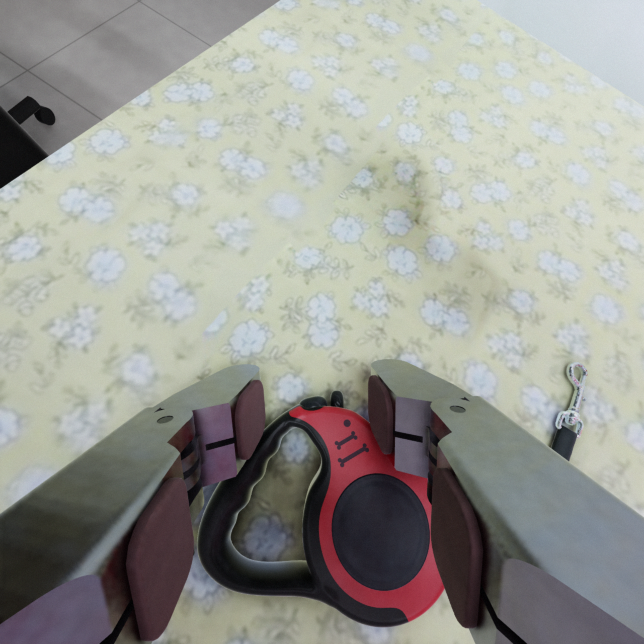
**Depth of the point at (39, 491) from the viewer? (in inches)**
2.6

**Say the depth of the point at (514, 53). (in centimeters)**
30.0

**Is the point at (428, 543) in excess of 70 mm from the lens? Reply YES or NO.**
YES.

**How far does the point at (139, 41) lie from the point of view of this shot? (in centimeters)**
121.7

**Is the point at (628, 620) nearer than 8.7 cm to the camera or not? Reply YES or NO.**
YES.

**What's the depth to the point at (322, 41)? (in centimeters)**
27.0

